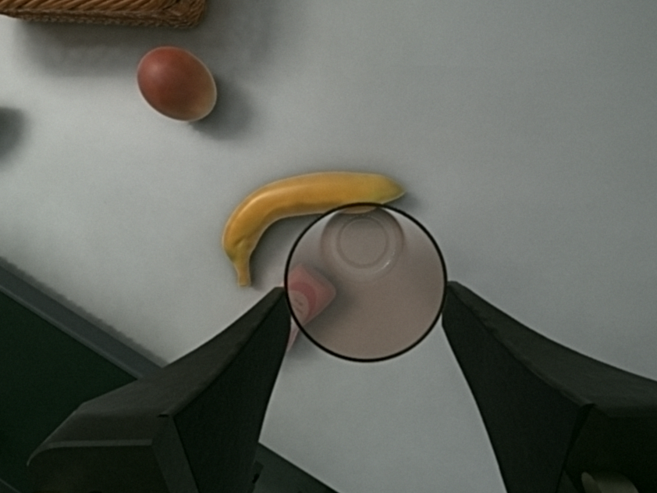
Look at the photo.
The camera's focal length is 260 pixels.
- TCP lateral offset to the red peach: 15.5 centimeters to the left
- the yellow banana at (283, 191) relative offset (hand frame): 7.0 centimeters to the left, 2.1 centimeters up, 13.3 centimeters forward
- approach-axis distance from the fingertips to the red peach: 15.5 centimeters
